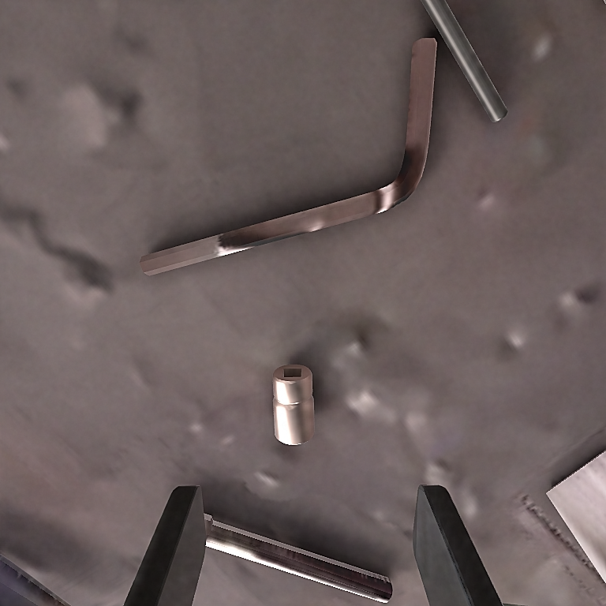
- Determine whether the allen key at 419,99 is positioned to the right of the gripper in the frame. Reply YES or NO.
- YES
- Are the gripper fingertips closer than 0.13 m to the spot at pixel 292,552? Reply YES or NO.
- YES
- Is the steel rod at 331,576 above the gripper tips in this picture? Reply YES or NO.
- NO.
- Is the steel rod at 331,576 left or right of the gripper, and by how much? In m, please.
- Looks like 0.011 m right.
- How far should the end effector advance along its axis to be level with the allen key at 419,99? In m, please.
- Approx. 0.042 m.
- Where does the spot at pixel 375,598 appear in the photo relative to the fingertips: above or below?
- The spot at pixel 375,598 appears below the fingertips in the photo.
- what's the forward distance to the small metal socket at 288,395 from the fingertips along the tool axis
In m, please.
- 0.034 m more.
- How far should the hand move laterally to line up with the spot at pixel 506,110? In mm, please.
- Around 57 mm right.
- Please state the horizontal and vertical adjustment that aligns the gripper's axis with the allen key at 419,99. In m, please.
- It's 0.032 m right and 0.104 m up.
